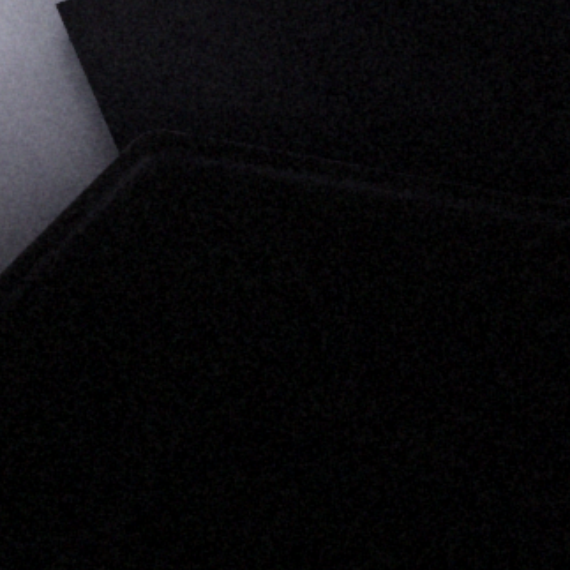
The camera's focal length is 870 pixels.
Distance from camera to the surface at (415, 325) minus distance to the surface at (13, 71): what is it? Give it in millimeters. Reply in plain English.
That's about -30 mm.
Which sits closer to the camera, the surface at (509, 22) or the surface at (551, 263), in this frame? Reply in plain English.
The nearer one is the surface at (551, 263).
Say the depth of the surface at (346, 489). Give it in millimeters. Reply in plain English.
Looks like 87 mm.
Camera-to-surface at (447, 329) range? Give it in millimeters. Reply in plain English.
About 85 mm from the camera.
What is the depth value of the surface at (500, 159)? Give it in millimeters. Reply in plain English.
Around 108 mm.
